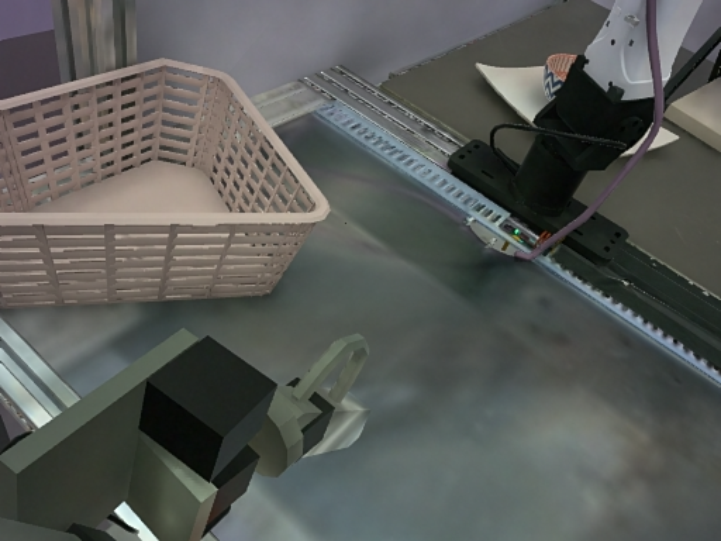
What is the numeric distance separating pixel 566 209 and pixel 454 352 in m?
0.249

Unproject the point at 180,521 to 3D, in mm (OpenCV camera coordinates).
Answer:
(-61, 86, 203)

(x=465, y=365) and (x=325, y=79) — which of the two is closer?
(x=465, y=365)

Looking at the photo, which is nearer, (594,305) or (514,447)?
(514,447)

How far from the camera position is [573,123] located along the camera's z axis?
0.574 m

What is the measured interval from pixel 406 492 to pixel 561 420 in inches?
5.75

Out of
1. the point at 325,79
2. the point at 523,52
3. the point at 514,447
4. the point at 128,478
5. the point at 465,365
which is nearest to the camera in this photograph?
the point at 128,478

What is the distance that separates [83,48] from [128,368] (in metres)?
0.385

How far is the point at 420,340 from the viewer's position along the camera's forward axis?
0.479 metres

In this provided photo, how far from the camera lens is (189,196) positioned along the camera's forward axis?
0.526 meters

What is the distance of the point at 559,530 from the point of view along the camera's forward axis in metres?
0.395

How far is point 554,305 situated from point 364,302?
0.183m

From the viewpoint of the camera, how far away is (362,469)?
1.282 ft

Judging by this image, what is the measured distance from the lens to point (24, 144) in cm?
43.6

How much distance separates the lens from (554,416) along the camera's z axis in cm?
45.9

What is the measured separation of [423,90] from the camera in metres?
0.771

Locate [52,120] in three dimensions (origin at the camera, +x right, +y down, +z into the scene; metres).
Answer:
(-0.229, -0.112, 0.444)
